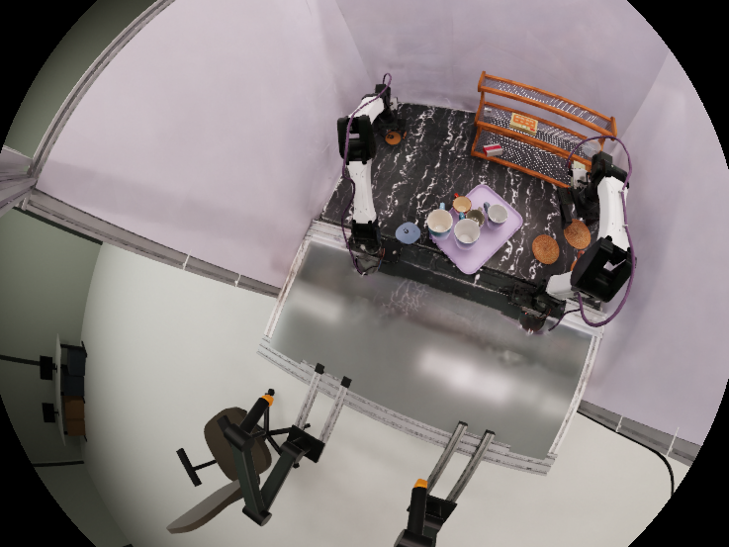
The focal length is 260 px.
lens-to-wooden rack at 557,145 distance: 26.3 inches.
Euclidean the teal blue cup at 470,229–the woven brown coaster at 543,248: 11.0 inches.
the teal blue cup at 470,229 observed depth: 32.1 inches.
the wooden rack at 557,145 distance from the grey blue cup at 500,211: 13.5 inches.
